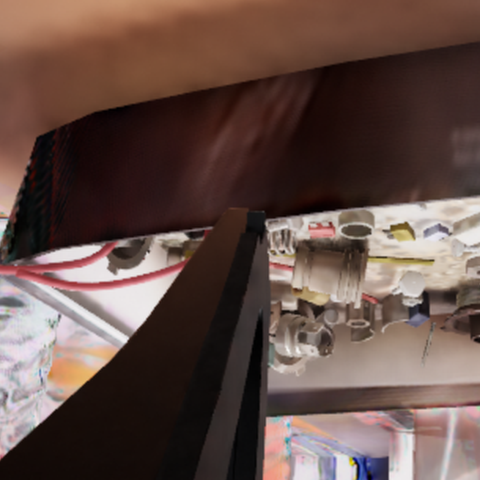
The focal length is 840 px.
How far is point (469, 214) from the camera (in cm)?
37.9
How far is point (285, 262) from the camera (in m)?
0.427
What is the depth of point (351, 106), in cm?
27.5
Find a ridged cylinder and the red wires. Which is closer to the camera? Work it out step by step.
Ridged cylinder: pixel (345, 277), depth ~ 39.3 cm
Red wires: pixel (22, 273), depth ~ 27.6 cm
Depths: 27.6 < 39.3
Closer to the camera: red wires
